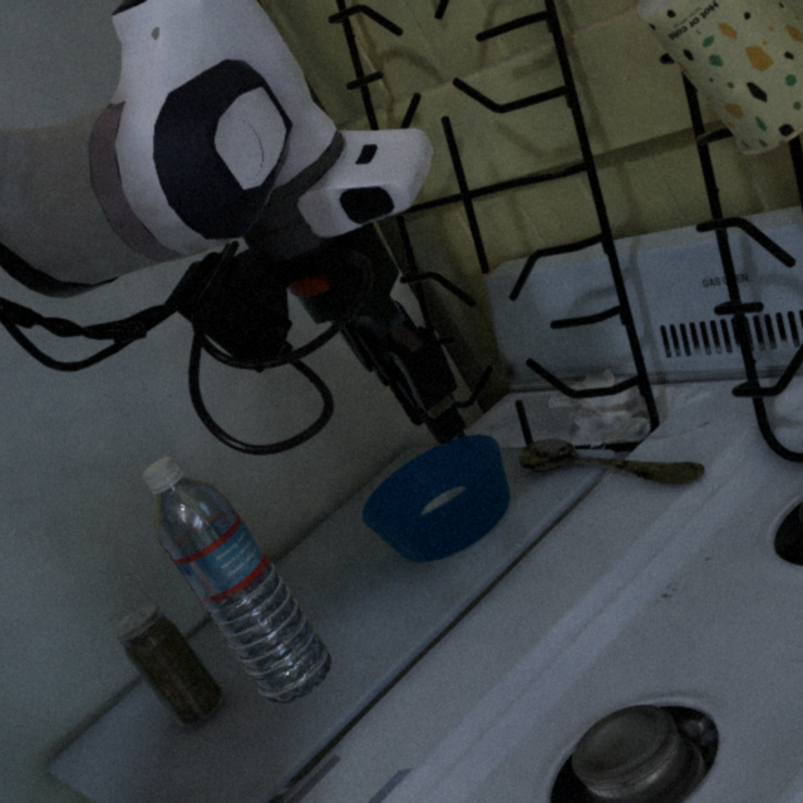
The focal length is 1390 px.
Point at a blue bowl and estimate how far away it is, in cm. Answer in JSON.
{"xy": [425, 541], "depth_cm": 103.3}
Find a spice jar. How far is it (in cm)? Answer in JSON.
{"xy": [201, 698], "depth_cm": 102.8}
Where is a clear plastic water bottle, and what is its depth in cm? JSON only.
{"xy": [217, 558], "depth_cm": 93.5}
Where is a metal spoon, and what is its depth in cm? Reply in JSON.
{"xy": [537, 461], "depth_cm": 110.6}
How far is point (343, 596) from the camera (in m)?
1.09
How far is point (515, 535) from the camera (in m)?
1.02
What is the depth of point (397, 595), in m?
1.04
